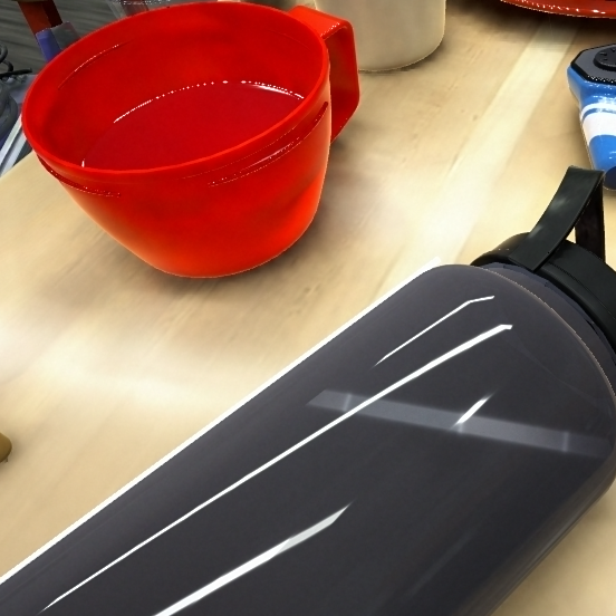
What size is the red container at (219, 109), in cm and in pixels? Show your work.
True size ≈ 13.2 cm
Opposite edges: (26, 139), (334, 139)
Size in pixels = 334 − 26 = 308 px
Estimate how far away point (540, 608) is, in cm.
21.0
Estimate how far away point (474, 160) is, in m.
0.36
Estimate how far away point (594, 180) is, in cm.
19.9
